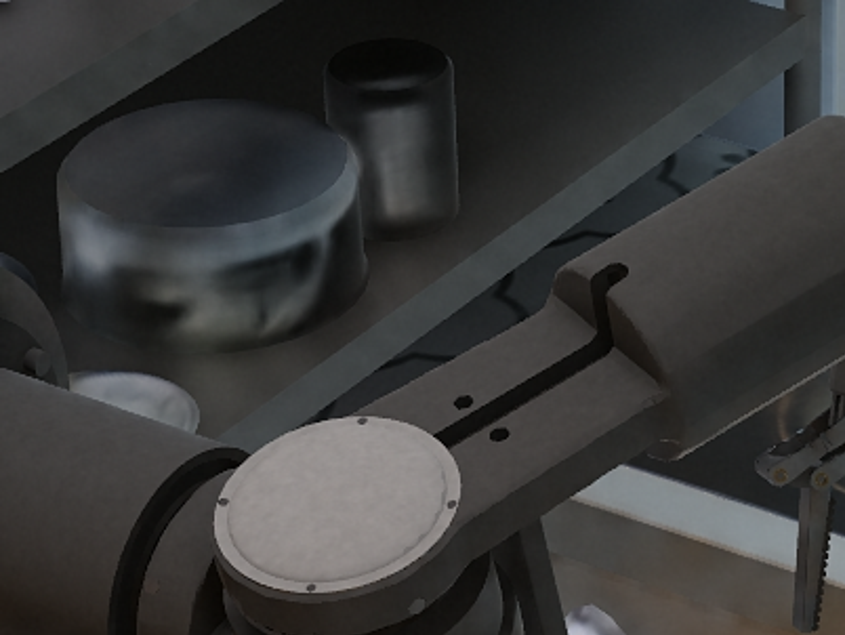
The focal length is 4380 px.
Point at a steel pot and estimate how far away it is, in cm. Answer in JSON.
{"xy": [190, 196], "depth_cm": 390.3}
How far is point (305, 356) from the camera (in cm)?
389.8
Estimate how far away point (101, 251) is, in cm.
389.0
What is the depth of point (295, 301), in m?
3.913
